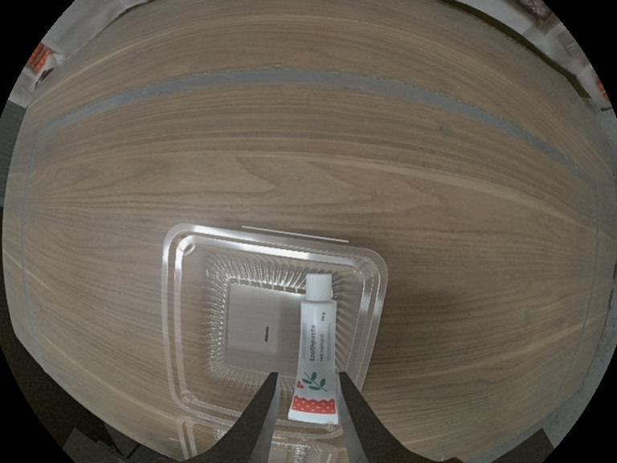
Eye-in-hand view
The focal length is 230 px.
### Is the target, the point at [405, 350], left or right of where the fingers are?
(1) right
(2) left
1

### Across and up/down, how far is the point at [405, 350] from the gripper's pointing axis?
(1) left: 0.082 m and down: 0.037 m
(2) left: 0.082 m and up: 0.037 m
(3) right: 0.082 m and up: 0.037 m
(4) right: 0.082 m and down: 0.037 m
4

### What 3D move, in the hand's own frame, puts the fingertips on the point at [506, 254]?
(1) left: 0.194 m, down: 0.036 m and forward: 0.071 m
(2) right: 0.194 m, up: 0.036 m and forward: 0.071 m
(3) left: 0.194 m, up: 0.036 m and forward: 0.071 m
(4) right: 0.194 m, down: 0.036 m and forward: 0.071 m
2

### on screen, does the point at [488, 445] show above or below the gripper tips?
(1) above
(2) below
2

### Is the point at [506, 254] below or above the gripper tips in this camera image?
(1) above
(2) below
1

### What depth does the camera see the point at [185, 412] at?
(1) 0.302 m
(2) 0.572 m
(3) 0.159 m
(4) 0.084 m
3

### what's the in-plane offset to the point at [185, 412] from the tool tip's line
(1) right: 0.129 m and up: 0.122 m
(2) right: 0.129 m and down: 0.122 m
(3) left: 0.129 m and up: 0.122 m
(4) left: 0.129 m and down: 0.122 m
4

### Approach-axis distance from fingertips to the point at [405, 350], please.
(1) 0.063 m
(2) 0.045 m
2

